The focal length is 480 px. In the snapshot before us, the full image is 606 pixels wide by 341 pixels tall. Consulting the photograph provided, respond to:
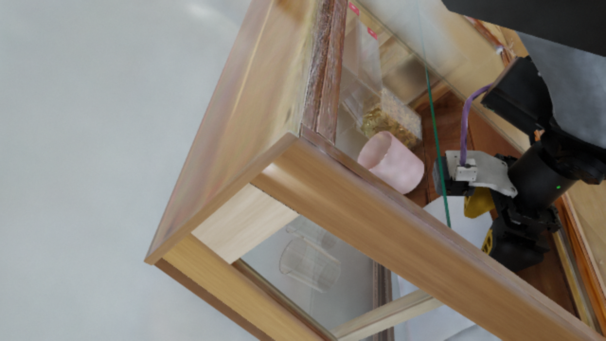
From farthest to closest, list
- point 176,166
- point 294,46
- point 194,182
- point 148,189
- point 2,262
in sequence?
point 176,166 → point 148,189 → point 2,262 → point 194,182 → point 294,46

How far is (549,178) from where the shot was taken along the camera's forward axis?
478 mm

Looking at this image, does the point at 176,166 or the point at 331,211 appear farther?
the point at 176,166

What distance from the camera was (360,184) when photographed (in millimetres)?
306

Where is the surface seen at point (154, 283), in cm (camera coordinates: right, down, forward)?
(-16.0, 12.2, 51.6)

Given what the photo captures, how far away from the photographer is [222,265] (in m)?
0.389

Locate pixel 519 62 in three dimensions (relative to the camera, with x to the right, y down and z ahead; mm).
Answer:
(201, -100, 443)

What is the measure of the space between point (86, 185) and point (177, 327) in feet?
0.603

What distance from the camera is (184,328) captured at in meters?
0.511

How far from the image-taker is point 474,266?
35.2cm

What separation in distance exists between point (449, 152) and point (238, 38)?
314 mm

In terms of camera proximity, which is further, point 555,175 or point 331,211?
point 555,175

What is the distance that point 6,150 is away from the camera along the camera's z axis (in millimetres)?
486

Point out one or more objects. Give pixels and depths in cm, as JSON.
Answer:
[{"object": "stacked clear boxes", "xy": [347, 119], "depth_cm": 68.7}]

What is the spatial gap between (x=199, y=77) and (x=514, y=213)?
0.498 m

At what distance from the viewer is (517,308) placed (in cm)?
38.4

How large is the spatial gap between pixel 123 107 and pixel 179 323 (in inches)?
11.20

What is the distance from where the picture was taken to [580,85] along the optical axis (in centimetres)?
31.4
